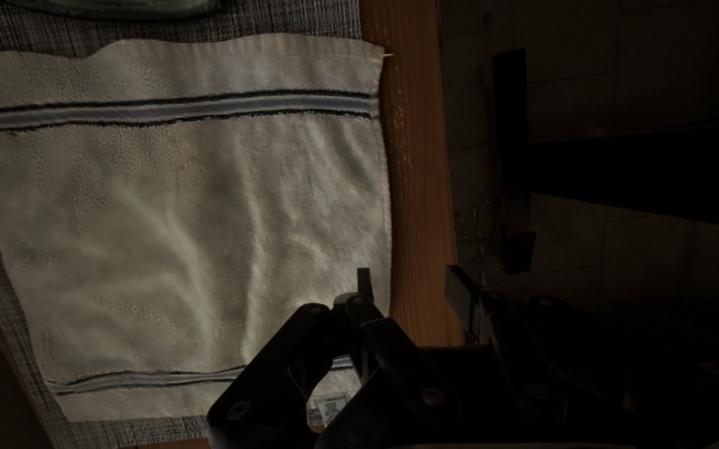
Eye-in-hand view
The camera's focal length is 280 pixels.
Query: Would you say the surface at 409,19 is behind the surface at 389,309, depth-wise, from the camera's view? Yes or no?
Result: no
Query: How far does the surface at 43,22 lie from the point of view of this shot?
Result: 191 millimeters
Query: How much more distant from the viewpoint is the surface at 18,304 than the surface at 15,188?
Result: 31 millimeters
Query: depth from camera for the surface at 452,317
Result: 257 millimeters
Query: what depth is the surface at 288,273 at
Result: 233 millimeters
